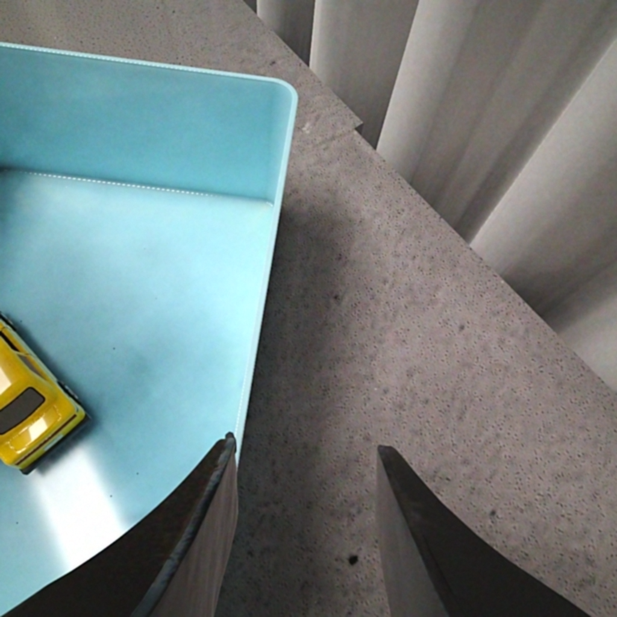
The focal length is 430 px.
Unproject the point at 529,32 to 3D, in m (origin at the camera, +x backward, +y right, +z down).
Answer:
(-0.284, 0.145, -0.180)

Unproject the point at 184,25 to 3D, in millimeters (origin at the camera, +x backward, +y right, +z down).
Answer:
(-433, -124, -283)

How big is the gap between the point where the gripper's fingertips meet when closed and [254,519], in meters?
0.147

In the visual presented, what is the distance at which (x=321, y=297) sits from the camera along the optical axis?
1.009 feet

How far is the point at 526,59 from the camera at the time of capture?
30.4 centimetres

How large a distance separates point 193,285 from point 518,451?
0.773ft

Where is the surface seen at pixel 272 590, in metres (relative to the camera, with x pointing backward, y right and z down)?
(-0.228, -0.019, 0.148)

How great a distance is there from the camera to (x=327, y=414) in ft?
0.889

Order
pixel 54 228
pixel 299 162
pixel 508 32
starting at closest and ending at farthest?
pixel 508 32 < pixel 54 228 < pixel 299 162

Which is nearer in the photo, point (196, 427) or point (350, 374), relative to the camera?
point (196, 427)

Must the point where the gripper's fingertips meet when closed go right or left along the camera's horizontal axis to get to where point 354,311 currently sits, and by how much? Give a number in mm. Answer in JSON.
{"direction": "right", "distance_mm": 33}

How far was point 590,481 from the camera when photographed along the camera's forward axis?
264 millimetres

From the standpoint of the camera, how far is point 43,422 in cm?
22.6

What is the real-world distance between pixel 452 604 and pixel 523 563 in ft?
0.765

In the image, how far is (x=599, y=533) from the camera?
25.2 cm

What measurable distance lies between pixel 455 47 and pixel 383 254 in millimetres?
139

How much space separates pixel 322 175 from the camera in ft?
1.175

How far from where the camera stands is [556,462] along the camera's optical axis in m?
0.268

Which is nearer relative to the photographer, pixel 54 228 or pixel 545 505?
pixel 545 505

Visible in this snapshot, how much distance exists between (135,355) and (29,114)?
176 millimetres

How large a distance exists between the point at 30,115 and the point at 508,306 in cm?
35.4

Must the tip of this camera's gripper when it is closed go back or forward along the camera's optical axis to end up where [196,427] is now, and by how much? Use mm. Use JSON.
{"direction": "forward", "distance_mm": 138}

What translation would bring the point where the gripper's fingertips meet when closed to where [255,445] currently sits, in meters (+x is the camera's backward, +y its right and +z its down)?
(-0.141, -0.031, 0.038)

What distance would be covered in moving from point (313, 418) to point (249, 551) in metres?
0.080

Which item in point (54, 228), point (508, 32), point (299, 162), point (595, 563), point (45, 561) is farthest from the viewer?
point (299, 162)

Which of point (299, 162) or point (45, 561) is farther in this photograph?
point (299, 162)

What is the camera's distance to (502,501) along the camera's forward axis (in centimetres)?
25.5
